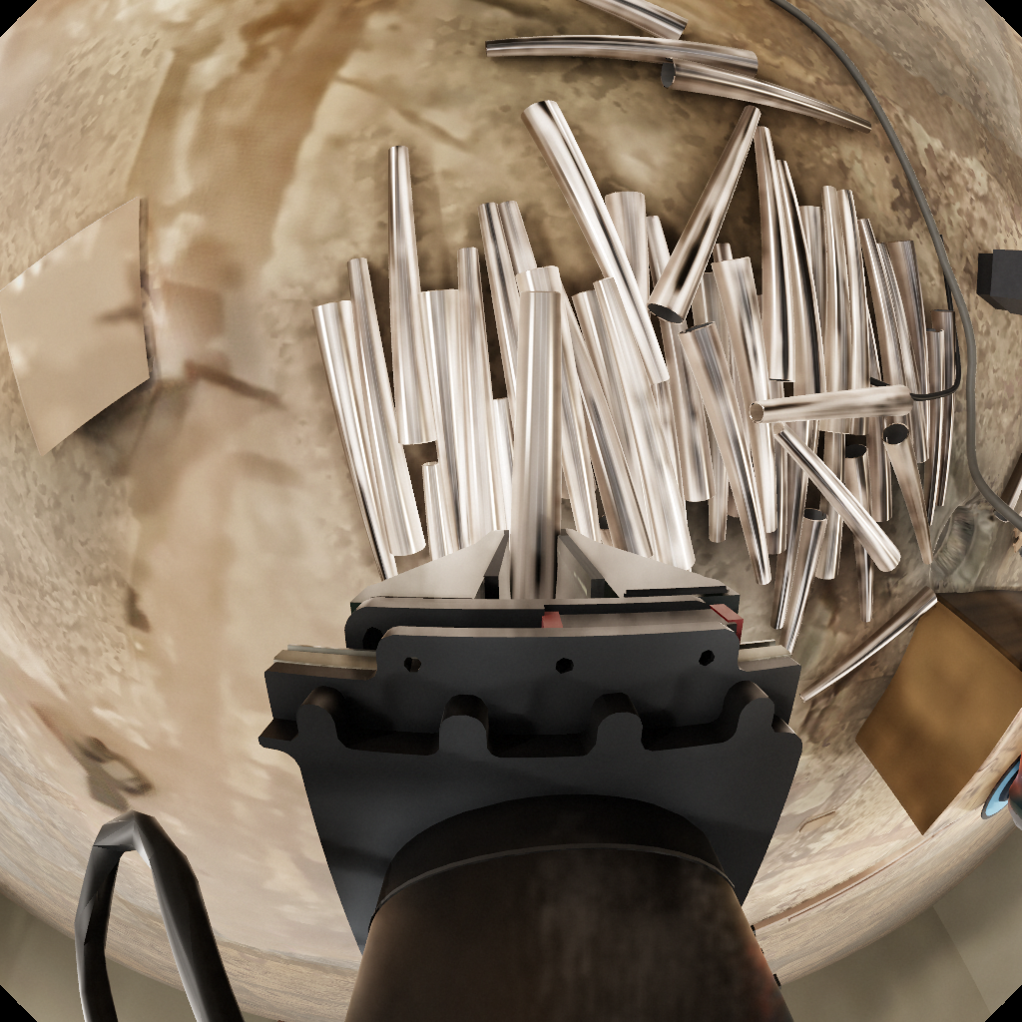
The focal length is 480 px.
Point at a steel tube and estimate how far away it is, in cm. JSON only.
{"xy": [843, 666], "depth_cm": 33.1}
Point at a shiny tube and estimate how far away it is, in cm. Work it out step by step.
Pixel: (540, 490)
Opposite edges: (514, 444), (561, 446)
Span in the image = √((561 - 514)² + (446 - 444)²) = 47 px
Physical span ≈ 1.3 cm
Distance from the camera = focal length × physical span / span in the image = 480 × 1.3 / 47 = 13.3 cm
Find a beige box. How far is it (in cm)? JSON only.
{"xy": [71, 375], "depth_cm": 20.3}
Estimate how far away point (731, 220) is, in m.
0.220
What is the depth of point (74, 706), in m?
0.313
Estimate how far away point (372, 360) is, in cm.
22.4
